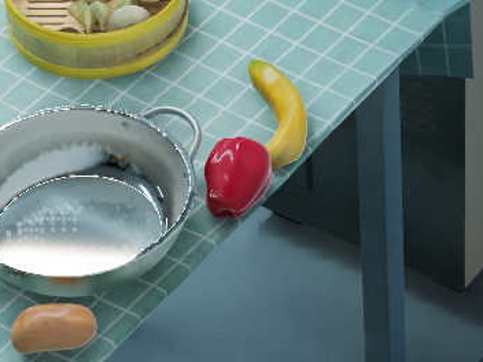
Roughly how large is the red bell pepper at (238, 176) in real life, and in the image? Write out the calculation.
Real span ≈ 9.2 cm
Endpoints: (238, 137), (238, 218)
Span in pixels = 218 - 137 = 81 px
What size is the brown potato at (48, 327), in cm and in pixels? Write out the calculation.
Real span ≈ 9.2 cm
Endpoints: (11, 331), (95, 323)
Span in pixels = sqrt((95 - 11)^2 + (331 - 323)^2) = 84 px
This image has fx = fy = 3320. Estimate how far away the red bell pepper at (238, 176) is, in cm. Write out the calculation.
Depth = focal length * real span / span in pixels = 3320 * 9.2 / 81 = 377.1 cm
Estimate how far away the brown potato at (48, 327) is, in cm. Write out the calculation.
Depth = focal length * real span / span in pixels = 3320 * 9.2 / 84 = 363.6 cm
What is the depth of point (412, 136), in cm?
446.9
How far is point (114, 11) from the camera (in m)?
4.01
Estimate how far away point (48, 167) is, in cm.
384.0
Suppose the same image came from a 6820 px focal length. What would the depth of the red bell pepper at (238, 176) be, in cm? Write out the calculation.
Depth = focal length * real span / span in pixels = 6820 * 9.2 / 81 = 774.6 cm
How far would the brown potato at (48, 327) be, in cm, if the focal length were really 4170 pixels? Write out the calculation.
Depth = focal length * real span / span in pixels = 4170 * 9.2 / 84 = 456.7 cm
